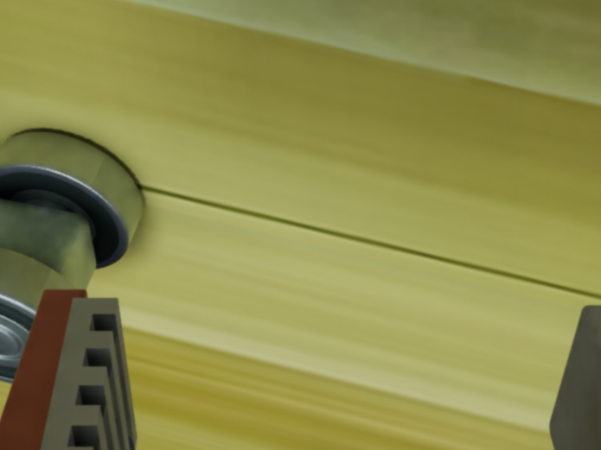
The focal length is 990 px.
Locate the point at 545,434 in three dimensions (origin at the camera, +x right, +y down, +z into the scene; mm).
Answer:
(62, 53, 257)

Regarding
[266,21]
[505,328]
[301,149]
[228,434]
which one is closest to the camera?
[266,21]

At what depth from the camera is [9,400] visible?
7.9 cm

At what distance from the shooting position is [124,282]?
245mm

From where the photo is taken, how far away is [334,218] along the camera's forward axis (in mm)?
210

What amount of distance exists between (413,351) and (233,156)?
2.84 inches

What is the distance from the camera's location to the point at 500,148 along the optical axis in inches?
7.26

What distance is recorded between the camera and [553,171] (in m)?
0.186

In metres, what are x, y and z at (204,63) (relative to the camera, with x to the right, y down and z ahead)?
(-0.018, -0.030, 0.184)

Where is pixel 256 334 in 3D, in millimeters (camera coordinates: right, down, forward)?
(-11, 28, 251)

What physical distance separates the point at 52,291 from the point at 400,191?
11.9cm

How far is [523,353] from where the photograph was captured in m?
0.232

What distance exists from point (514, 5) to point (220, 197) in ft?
0.259

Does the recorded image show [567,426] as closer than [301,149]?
Yes

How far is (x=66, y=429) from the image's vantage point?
0.252 feet

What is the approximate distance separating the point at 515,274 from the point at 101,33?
9.8 cm

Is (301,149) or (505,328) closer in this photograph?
(301,149)

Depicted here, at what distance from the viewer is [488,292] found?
0.218 meters

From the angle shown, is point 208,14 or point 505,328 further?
point 505,328

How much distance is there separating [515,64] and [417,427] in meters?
0.129

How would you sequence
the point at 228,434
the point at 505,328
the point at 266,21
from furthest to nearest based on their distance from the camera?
the point at 228,434
the point at 505,328
the point at 266,21

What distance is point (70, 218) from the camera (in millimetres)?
203
